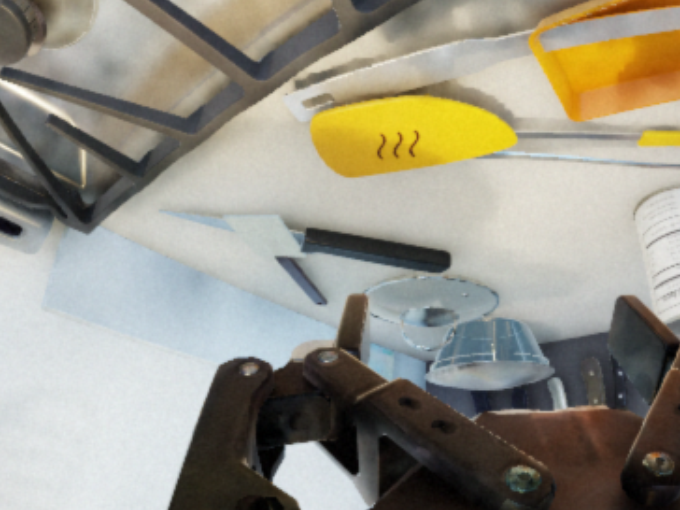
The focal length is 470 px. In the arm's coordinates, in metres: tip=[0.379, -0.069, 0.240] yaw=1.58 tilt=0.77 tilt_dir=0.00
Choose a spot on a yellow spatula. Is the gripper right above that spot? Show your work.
Yellow spatula: at (434, 139)
Where the gripper would land: (467, 49)
Error right in the image: about -0.015 m
Error up in the image: about -0.063 m
Image right, in the arm's axes = (cos(yaw), sin(yaw)) = (cos(1.58), sin(1.58)) = (-0.009, 1.000)
Image up, in the arm's axes = (-sin(yaw), cos(yaw)) = (-1.000, -0.009)
Move = error right * image right + error up * image up = -0.015 * (-0.009, 1.000) + (-0.063) * (-1.000, -0.009) = (0.063, -0.014) m
New position = tip + move = (0.379, -0.069) + (0.063, -0.014) = (0.442, -0.083) m
Length of the move = sqrt(0.063^2 + (-0.014)^2) = 0.065 m
Lined up (within 0.02 m)? 0.065 >= 0.02, so no
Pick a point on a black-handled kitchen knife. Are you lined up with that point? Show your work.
Black-handled kitchen knife: at (398, 258)
Where the gripper would land: (467, 49)
Error right in the image: about -0.036 m
Error up in the image: about -0.244 m
Image right, in the arm's axes = (cos(yaw), sin(yaw)) = (cos(1.58), sin(1.58)) = (-0.009, 1.000)
Image up, in the arm's axes = (-sin(yaw), cos(yaw)) = (-1.000, -0.009)
Move = error right * image right + error up * image up = -0.036 * (-0.009, 1.000) + (-0.244) * (-1.000, -0.009) = (0.244, -0.034) m
New position = tip + move = (0.379, -0.069) + (0.244, -0.034) = (0.623, -0.103) m
Length of the move = sqrt(0.244^2 + (-0.034)^2) = 0.246 m
Lined up (within 0.02 m)? 0.246 >= 0.02, so no
